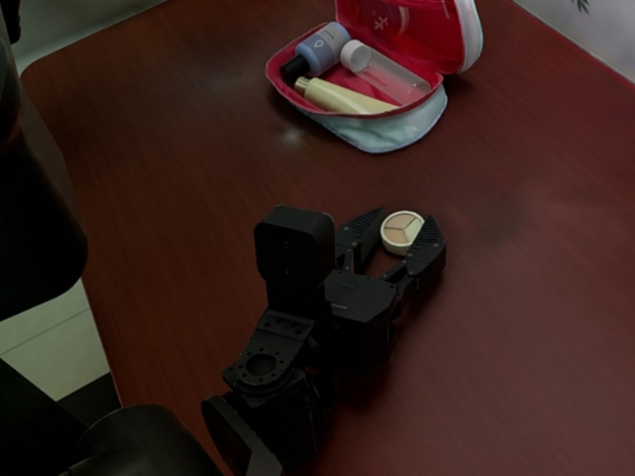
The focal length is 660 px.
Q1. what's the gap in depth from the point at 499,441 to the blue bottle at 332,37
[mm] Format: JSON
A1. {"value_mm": 299}

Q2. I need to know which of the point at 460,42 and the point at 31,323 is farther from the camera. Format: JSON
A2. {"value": "point at 31,323"}

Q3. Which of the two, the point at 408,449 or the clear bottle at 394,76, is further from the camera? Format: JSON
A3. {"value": "clear bottle at 394,76"}

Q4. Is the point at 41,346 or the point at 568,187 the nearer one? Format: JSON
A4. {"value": "point at 568,187"}

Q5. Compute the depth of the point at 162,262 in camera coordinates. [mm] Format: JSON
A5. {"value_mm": 705}

